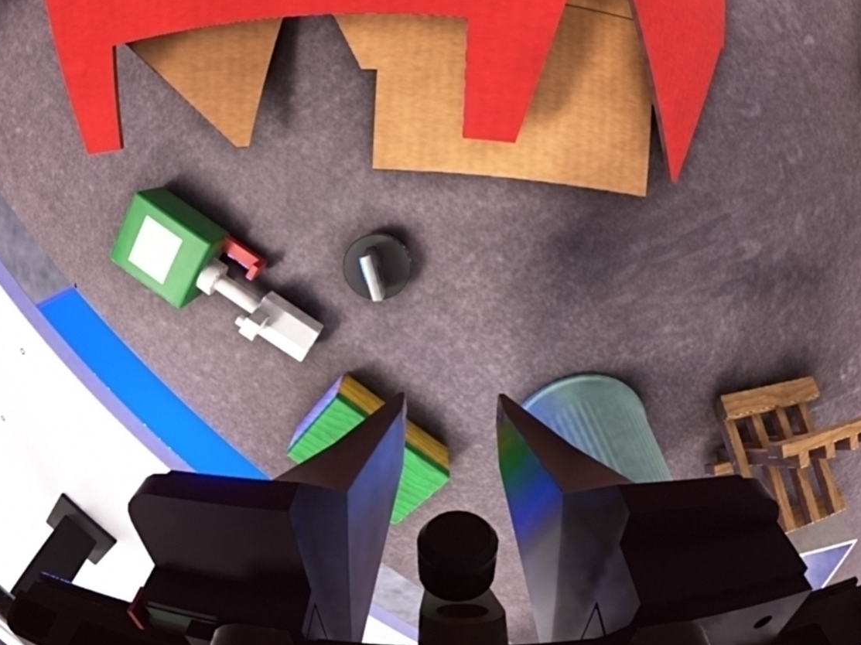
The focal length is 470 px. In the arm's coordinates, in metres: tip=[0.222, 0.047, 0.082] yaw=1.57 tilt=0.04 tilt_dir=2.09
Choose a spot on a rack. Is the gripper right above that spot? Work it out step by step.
Rack: pixel (770, 399)
Going straight down, the gripper lands at: (443, 311)
Error right in the image ≈ 0.197 m
Error up in the image ≈ -0.045 m
Image right, in the arm's axes = (cos(yaw), sin(yaw)) = (cos(1.57), sin(1.57)) = (0.001, 1.000)
Image up, in the arm's axes = (-sin(yaw), cos(yaw)) = (-1.000, 0.001)
Move = error right × image right + error up × image up = 0.197 × (0.001, 1.000) + (-0.045) × (-1.000, 0.001) = (0.045, 0.197) m
New position = tip + move = (0.222, 0.047) + (0.045, 0.197) = (0.267, 0.244) m
Distance to move = √(0.045² + 0.197²) = 0.202 m
Lined up (within 0.02 m)? 0.202 ≥ 0.02, so no
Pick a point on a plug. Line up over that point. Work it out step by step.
Plug: pixel (366, 267)
Going straight down, the gripper lands at: (443, 311)
Error right in the image ≈ -0.031 m
Error up in the image ≈ 0.029 m
Image right, in the arm's axes = (cos(yaw), sin(yaw)) = (cos(1.57), sin(1.57)) = (0.001, 1.000)
Image up, in the arm's axes = (-sin(yaw), cos(yaw)) = (-1.000, 0.001)
Move = error right × image right + error up × image up = -0.031 × (0.001, 1.000) + 0.029 × (-1.000, 0.001) = (-0.029, -0.031) m
New position = tip + move = (0.222, 0.047) + (-0.029, -0.031) = (0.193, 0.016) m
Distance to move = √((-0.029)² + (-0.031)²) = 0.042 m
Already lined up (within 0.02 m)? 0.042 ≥ 0.02, so no
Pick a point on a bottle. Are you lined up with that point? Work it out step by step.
Bottle: pixel (182, 247)
Going straight down, the gripper lands at: (443, 311)
Error right in the image ≈ -0.116 m
Error up in the image ≈ 0.040 m
Image right, in the arm's axes = (cos(yaw), sin(yaw)) = (cos(1.57), sin(1.57)) = (0.001, 1.000)
Image up, in the arm's axes = (-sin(yaw), cos(yaw)) = (-1.000, 0.001)
Move = error right × image right + error up × image up = -0.116 × (0.001, 1.000) + 0.040 × (-1.000, 0.001) = (-0.040, -0.116) m
New position = tip + move = (0.222, 0.047) + (-0.040, -0.116) = (0.182, -0.069) m
Distance to move = √((-0.040)² + (-0.116)²) = 0.123 m
Lined up (within 0.02 m)? 0.123 ≥ 0.02, so no
